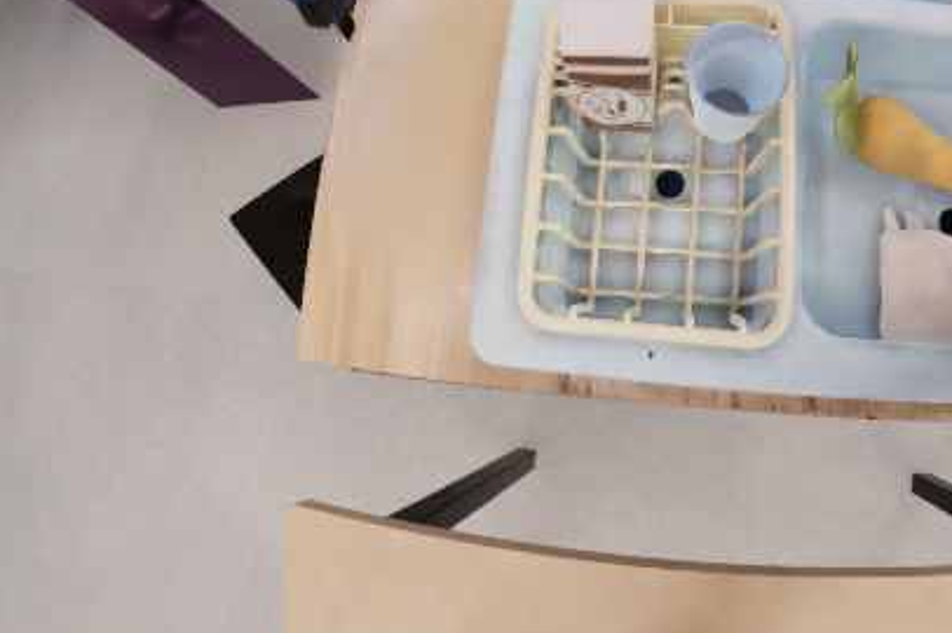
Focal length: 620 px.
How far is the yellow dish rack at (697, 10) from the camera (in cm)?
30.8
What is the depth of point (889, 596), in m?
0.35
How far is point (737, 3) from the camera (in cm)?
29.8
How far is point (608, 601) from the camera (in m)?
0.39
